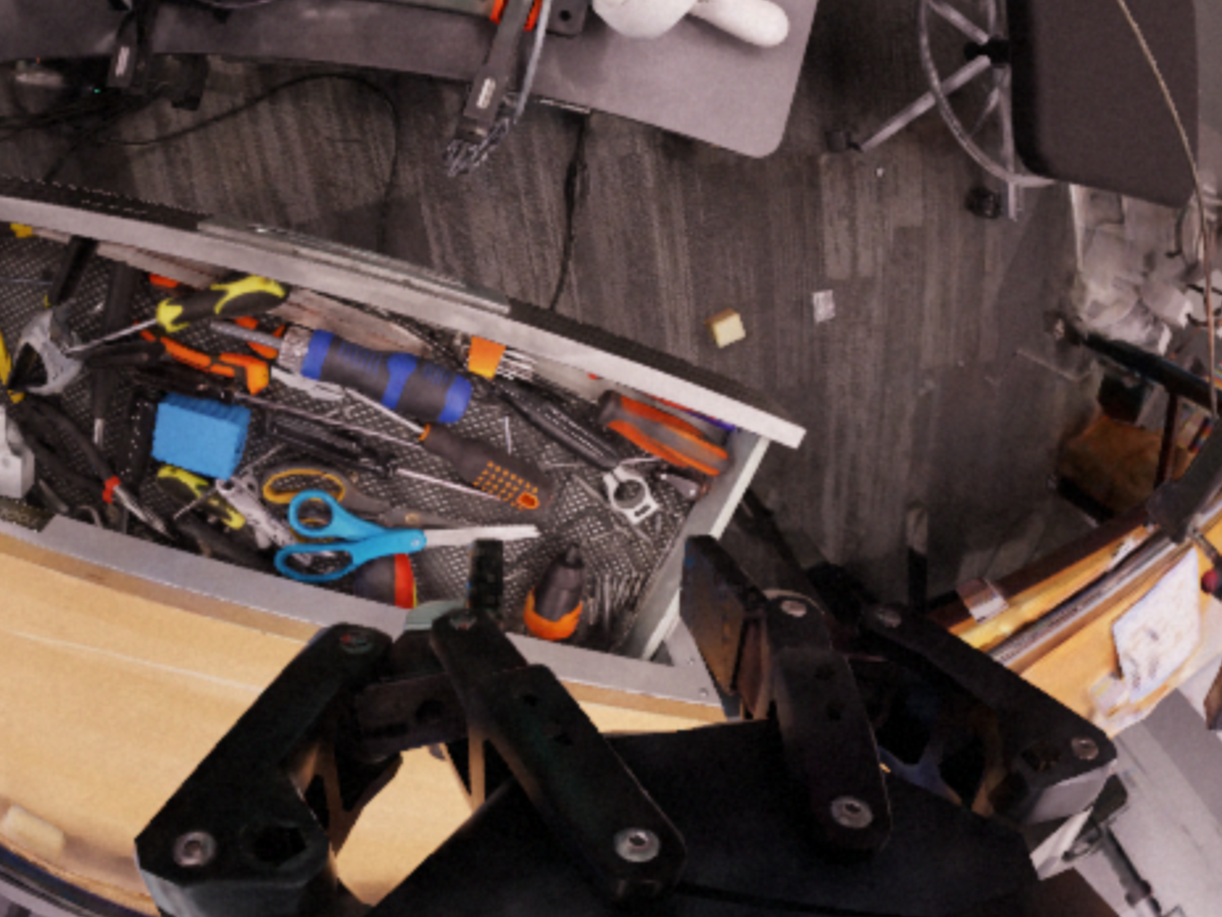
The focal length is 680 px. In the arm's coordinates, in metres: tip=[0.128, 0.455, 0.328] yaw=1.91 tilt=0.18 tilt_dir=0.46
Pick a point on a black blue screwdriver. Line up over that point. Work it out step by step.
Black blue screwdriver: at (414, 380)
Where the gripper would land: (509, 311)
Offset right in the picture ≈ -0.059 m
Offset up in the picture ≈ -0.047 m
Picture right, in the arm's axes = (cos(yaw), sin(yaw)) = (cos(1.91), sin(1.91)) = (-0.333, 0.943)
Picture up, in the arm's axes = (-sin(yaw), cos(yaw)) = (-0.943, -0.333)
Move = offset right · picture right + offset up · picture up = -0.059 · (-0.333, 0.943) + (-0.047) · (-0.943, -0.333) = (0.064, -0.040) m
Target = tip + move = (0.128, 0.455) + (0.064, -0.040) = (0.192, 0.415) m
Length of the move = √(0.064² + (-0.040)²) = 0.075 m
Lined up before the move (within 0.02 m)? 0.075 ≥ 0.02, so no
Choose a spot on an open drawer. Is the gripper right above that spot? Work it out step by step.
Open drawer: at (111, 214)
Where the gripper would land: (509, 311)
Offset right in the picture ≈ -0.241 m
Offset up in the picture ≈ 0.079 m
Picture right, in the arm's axes = (cos(yaw), sin(yaw)) = (cos(1.91), sin(1.91)) = (-0.333, 0.943)
Picture up, in the arm's axes = (-sin(yaw), cos(yaw)) = (-0.943, -0.333)
Move = offset right · picture right + offset up · picture up = -0.241 · (-0.333, 0.943) + 0.079 · (-0.943, -0.333) = (0.006, -0.254) m
Target = tip + move = (0.128, 0.455) + (0.006, -0.254) = (0.134, 0.201) m
Length of the move = √(0.006² + (-0.254)²) = 0.254 m
Lined up (within 0.02 m)? 0.254 ≥ 0.02, so no
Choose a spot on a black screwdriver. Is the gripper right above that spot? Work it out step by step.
Black screwdriver: at (535, 496)
Where the gripper would land: (509, 311)
Offset right in the picture ≈ 0.023 m
Offset up in the picture ≈ -0.137 m
Picture right, in the arm's axes = (cos(yaw), sin(yaw)) = (cos(1.91), sin(1.91)) = (-0.333, 0.943)
Picture up, in the arm's axes = (-sin(yaw), cos(yaw)) = (-0.943, -0.333)
Move = offset right · picture right + offset up · picture up = 0.023 · (-0.333, 0.943) + (-0.137) · (-0.943, -0.333) = (0.122, 0.067) m
Target = tip + move = (0.128, 0.455) + (0.122, 0.067) = (0.250, 0.522) m
Length of the move = √(0.122² + 0.067²) = 0.139 m
Lined up (within 0.02 m)? 0.139 ≥ 0.02, so no
